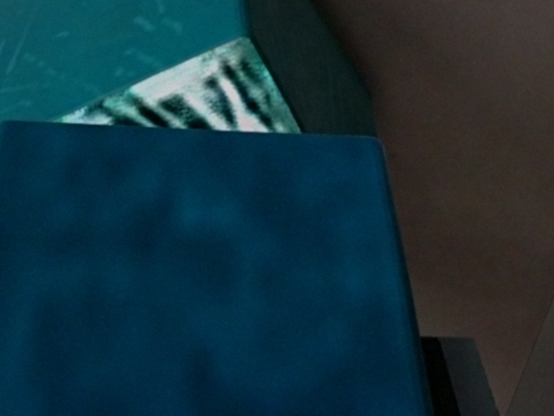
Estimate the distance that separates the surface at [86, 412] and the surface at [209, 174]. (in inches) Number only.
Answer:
1.6
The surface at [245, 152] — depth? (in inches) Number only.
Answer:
4.7
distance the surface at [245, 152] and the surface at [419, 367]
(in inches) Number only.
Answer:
1.6
